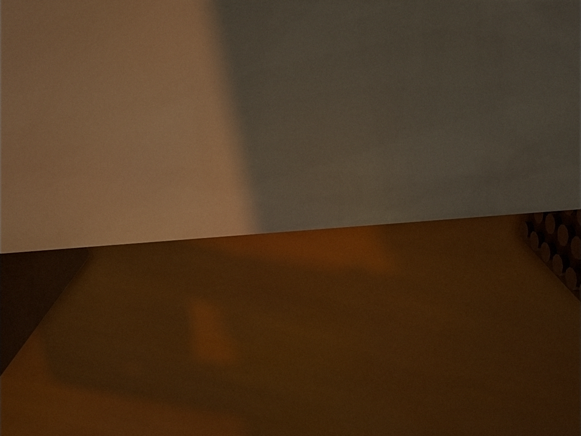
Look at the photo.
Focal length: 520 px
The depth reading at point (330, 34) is 26 mm.
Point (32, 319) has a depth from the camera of 72 mm.
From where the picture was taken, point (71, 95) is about 26 mm away.
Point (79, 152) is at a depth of 27 mm.
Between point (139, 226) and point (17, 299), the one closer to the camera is point (139, 226).
